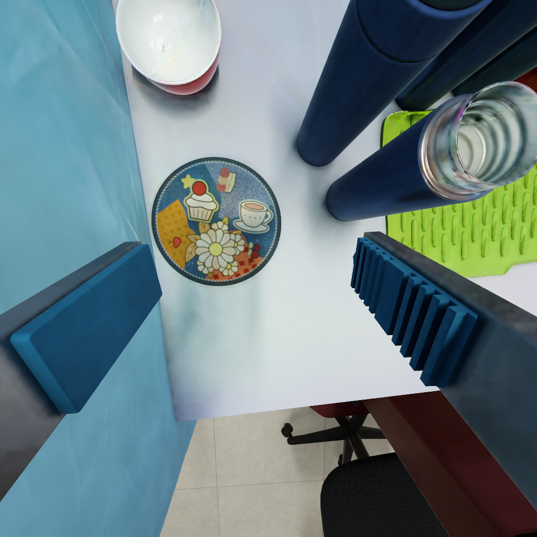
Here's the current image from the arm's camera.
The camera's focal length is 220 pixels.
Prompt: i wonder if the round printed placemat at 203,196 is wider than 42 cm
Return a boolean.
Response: false

